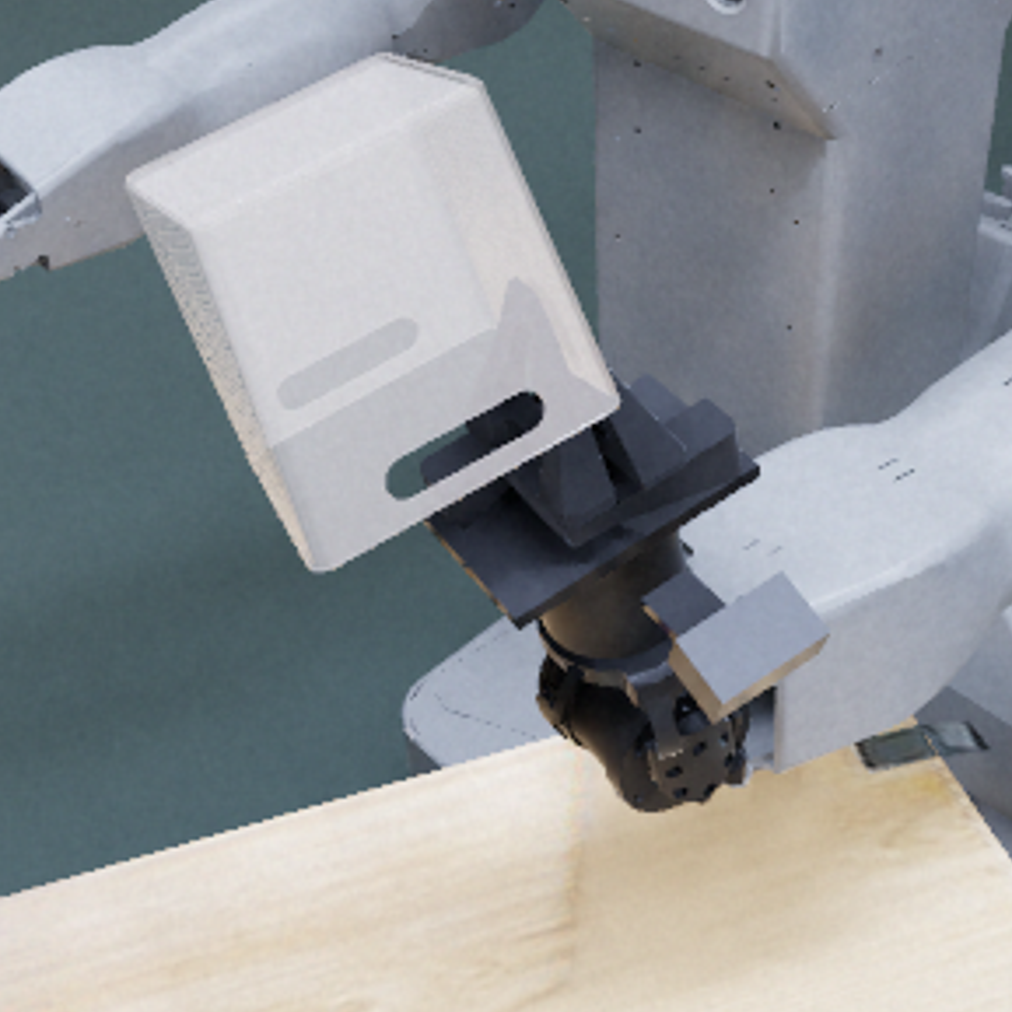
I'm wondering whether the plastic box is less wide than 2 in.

nope

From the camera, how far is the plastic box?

20.1 in

